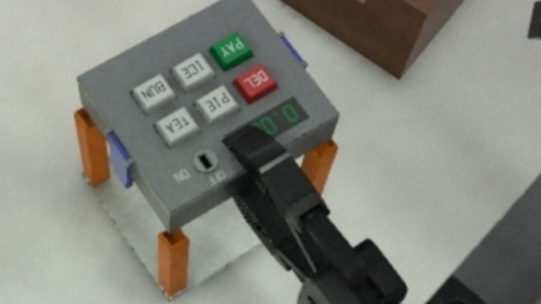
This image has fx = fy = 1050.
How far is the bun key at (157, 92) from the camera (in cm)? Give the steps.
Real size ≈ 2.8 cm
Endpoints: (137, 104), (169, 85)
Size in the image = √((169 - 137)² + (104 - 85)²) = 37 px
Distance from the camera = focal length · real size / size in the image = 1050 · 2.8 / 37 = 79.5 cm
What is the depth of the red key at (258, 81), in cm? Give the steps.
Real size ≈ 2.7 cm
Endpoints: (239, 93), (269, 75)
Size in the image = √((269 - 239)² + (93 - 75)²) = 35 px
Distance from the camera = focal length · real size / size in the image = 1050 · 2.7 / 35 = 81.0 cm
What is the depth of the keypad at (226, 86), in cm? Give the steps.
Real size ≈ 16.9 cm
Endpoints: (109, 155), (293, 47)
Size in the image = √((293 - 109)² + (155 - 47)²) = 213 px
Distance from the camera = focal length · real size / size in the image = 1050 · 16.9 / 213 = 83.3 cm
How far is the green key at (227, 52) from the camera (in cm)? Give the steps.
Real size ≈ 2.8 cm
Endpoints: (215, 60), (246, 42)
Size in the image = √((246 - 215)² + (60 - 42)²) = 36 px
Distance from the camera = focal length · real size / size in the image = 1050 · 2.8 / 36 = 81.7 cm
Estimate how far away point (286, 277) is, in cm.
96.2
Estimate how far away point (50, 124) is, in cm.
101.7
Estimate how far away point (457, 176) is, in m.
1.007
